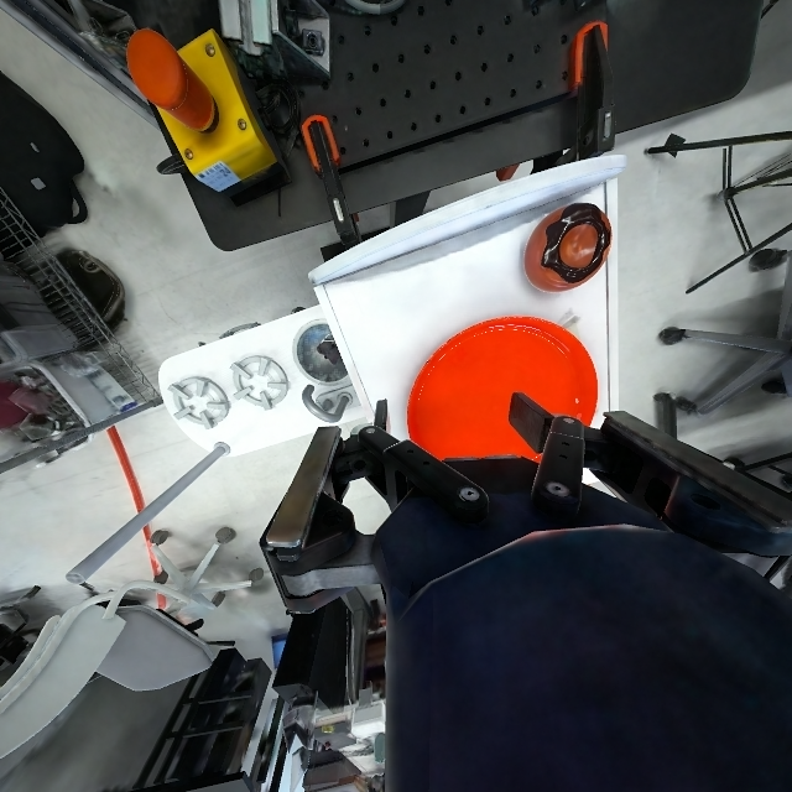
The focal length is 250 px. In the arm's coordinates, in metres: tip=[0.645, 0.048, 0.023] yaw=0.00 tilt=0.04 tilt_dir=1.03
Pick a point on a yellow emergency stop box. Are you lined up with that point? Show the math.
Yellow emergency stop box: at (214, 139)
Going straight down, the gripper lands at: (429, 374)
Error right in the image ≈ -0.180 m
Error up in the image ≈ 0.209 m
Image right, in the arm's axes = (cos(yaw), sin(yaw)) = (cos(0.00), sin(0.00)) = (1.000, 0.000)
Image up, in the arm's axes = (-sin(yaw), cos(yaw)) = (0.000, 1.000)
Move = error right × image right + error up × image up = -0.180 × (1.000, 0.000) + 0.209 × (0.000, 1.000) = (-0.180, 0.209) m
Goal = tip + move = (0.645, 0.048) + (-0.180, 0.209) = (0.465, 0.257) m
Distance to move = √((-0.180)² + 0.209²) = 0.276 m
Lined up (within 0.02 m)? 0.276 ≥ 0.02, so no
